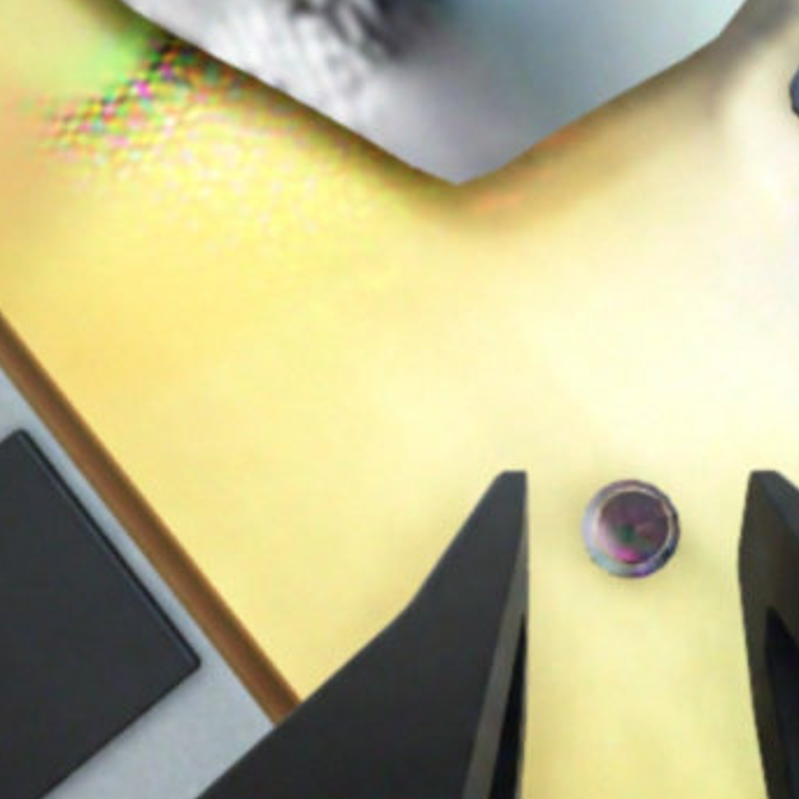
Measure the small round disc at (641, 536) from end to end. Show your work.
Actual size ≈ 1.3 cm
Opposite edges: (592, 500), (670, 558)
Size in pixels = √((670 − 592)² + (558 − 500)²) = 97 px
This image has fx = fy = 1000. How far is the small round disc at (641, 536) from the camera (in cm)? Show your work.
Depth = focal length × actual size / size in pixels = 1000 × 1.3 / 97 = 13.4 cm
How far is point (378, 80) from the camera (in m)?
0.133
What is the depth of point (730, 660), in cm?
13.1
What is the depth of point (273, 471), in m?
0.135
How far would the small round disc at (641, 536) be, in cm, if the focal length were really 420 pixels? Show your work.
Depth = focal length × actual size / size in pixels = 420 × 1.3 / 97 = 5.6 cm
